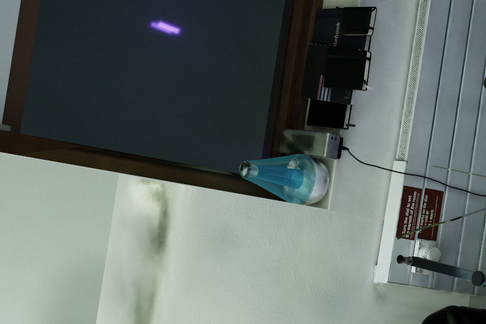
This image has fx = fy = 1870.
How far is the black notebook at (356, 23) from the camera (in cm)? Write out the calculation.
Physical size ~ 6.9 cm
Edges: (356, 7), (356, 35)
Apparent size = 35 - 7 = 28 px
Distance = focal length * physical size / apparent size = 1870 * 6.9 / 28 = 460.8 cm
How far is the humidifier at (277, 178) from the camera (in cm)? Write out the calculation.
Physical size ~ 10.0 cm
Edges: (275, 157), (280, 197)
Apparent size = sqrt((280 - 275)**2 + (197 - 157)**2) = 40 px
Distance = focal length * physical size / apparent size = 1870 * 10.0 / 40 = 467.5 cm
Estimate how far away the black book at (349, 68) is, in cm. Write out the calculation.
Physical size ~ 9.5 cm
Edges: (348, 89), (351, 49)
Apparent size = sqrt((351 - 348)**2 + (89 - 49)**2) = 40 px
Distance = focal length * physical size / apparent size = 1870 * 9.5 / 40 = 444.1 cm
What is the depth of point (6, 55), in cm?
416.4
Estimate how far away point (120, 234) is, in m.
4.137
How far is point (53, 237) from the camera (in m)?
4.037
